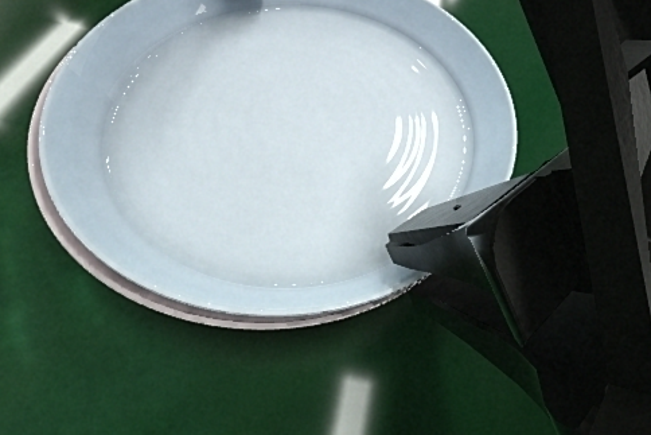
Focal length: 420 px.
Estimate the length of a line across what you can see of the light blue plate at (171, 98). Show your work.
Physical size: about 17.5 cm
Edge pixels: (39, 139), (516, 139)
Size in the image = 516 - 39 = 477 px
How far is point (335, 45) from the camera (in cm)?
21.3
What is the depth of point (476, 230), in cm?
7.2
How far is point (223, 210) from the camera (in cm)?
15.3
